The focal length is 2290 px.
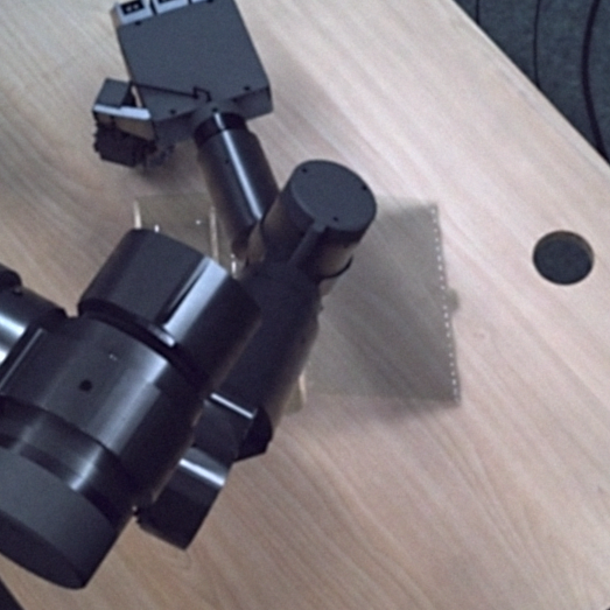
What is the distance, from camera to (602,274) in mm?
1838

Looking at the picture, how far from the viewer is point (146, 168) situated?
1.856m

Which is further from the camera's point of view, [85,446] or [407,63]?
[407,63]

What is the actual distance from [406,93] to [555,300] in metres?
0.225

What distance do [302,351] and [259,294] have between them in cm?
4.8

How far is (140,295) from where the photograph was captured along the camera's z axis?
1.131 meters

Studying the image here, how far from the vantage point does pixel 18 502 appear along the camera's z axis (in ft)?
3.560

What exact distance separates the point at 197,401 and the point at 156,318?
0.156ft

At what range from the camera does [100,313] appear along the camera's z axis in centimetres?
114.0

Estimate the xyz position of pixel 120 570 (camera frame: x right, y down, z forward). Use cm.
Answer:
(-13.9, 20.1, 172.6)

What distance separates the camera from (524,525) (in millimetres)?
1742

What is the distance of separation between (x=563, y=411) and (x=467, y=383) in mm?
79

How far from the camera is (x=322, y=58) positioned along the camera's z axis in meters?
1.930

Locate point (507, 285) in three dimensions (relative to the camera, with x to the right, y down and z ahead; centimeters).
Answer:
(16.3, -1.6, 183.4)

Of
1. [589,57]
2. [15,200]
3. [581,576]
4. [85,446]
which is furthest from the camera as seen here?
[589,57]

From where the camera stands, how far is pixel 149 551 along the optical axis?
1733mm

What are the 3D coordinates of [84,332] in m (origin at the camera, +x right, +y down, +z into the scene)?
(-0.109, 0.014, 1.126)

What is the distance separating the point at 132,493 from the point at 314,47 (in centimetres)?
87.5

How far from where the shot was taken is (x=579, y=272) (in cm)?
254.3

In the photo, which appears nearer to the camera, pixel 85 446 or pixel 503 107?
pixel 85 446

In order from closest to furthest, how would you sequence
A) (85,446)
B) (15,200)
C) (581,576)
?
(85,446) → (581,576) → (15,200)

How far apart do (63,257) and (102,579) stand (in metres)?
0.277
